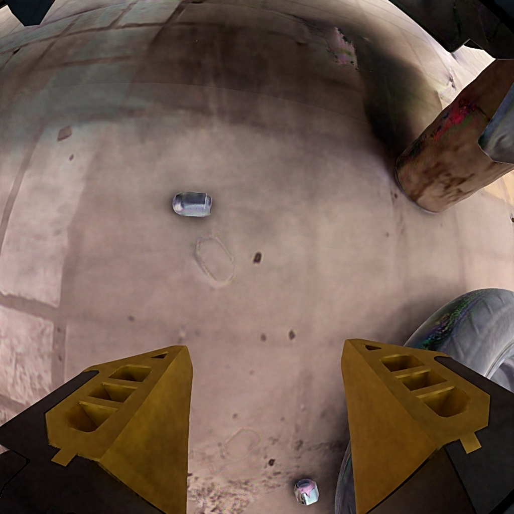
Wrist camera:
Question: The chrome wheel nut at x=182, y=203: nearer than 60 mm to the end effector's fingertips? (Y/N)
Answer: N

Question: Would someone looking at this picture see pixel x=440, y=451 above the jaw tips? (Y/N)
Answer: N

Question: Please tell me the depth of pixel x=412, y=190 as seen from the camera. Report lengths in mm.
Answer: 243

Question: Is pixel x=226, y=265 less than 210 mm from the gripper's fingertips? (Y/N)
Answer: Y

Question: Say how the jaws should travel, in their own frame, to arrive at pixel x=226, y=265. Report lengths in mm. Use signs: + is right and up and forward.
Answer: -28, -20, +115

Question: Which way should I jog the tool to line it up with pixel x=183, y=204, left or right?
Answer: left

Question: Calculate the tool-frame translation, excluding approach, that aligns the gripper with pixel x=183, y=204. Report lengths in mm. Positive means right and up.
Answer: -59, +27

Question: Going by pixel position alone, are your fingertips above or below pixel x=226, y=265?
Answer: below

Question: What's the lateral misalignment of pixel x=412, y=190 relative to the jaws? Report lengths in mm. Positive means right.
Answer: +162

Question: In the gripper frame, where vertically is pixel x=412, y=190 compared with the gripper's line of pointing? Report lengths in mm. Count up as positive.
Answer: +35

